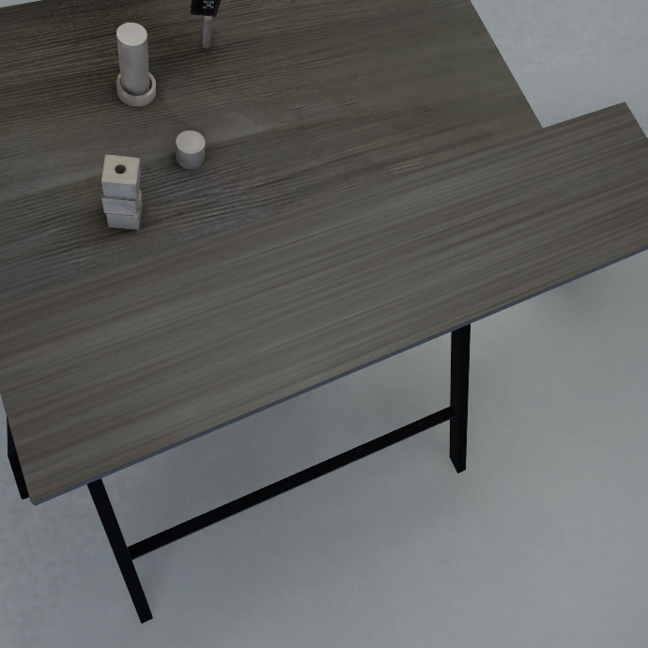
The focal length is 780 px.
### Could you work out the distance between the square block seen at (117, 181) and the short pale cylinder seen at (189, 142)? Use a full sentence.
The Euclidean distance from the square block seen at (117, 181) to the short pale cylinder seen at (189, 142) measures 11.7 cm.

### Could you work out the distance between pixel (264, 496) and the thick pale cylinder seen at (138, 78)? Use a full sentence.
The Euclidean distance from pixel (264, 496) to the thick pale cylinder seen at (138, 78) measures 74.1 cm.

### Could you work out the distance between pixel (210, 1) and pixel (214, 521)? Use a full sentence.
The Euclidean distance from pixel (210, 1) to pixel (214, 521) measures 82.8 cm.

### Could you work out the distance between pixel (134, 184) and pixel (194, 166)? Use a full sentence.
The Euclidean distance from pixel (134, 184) to pixel (194, 166) measures 12.0 cm.

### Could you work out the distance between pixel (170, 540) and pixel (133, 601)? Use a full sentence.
The Euclidean distance from pixel (170, 540) to pixel (133, 601) measures 12.0 cm.

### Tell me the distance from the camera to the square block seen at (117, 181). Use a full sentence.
The square block seen at (117, 181) has a depth from the camera of 70.6 cm.

